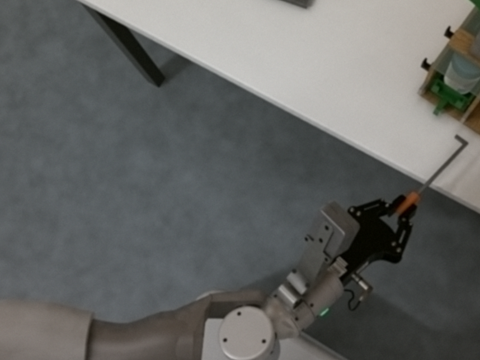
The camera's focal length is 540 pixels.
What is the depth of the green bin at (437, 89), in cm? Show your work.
Real span ≈ 5.9 cm
Opposite edges: (428, 87), (463, 110)
Apparent span = √((463 - 428)² + (110 - 87)²) = 42 px
Depth = focal length × real span / apparent span = 540 × 5.9 / 42 = 75.9 cm
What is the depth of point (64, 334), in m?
0.530
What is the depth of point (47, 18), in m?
1.499
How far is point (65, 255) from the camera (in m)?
1.365
